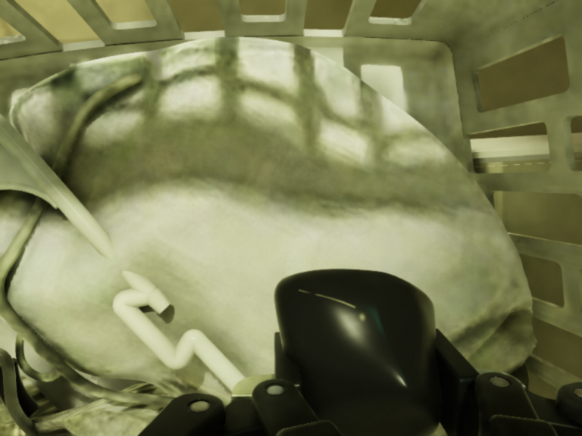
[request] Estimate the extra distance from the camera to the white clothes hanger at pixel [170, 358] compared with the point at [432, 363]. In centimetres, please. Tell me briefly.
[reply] Depth difference is 4.1 cm.
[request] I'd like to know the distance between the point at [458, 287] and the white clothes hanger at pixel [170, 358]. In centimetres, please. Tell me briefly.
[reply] 12.0 cm or so.
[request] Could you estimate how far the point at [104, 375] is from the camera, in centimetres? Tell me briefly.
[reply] It's about 20.9 cm away.
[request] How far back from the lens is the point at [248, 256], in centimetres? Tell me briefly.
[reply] It's roughly 19.2 cm from the lens.
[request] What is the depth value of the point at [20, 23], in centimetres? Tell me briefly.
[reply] It's 21.1 cm away.
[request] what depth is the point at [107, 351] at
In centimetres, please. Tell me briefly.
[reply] 19.8 cm or so.
